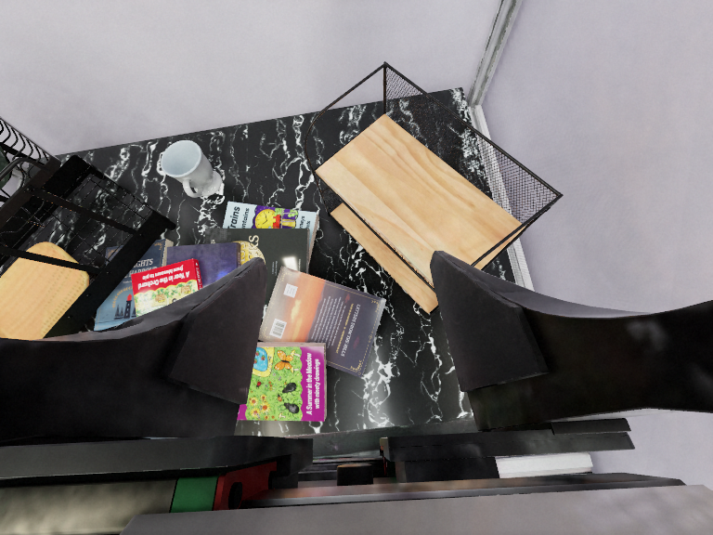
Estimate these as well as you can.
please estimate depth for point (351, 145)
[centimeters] Roughly 46.5 centimetres
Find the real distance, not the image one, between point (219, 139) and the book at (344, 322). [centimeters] Roughly 55.4 centimetres
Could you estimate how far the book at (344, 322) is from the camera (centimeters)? Roughly 52.4 centimetres
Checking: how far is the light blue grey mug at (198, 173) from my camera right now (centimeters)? Roughly 59.0 centimetres
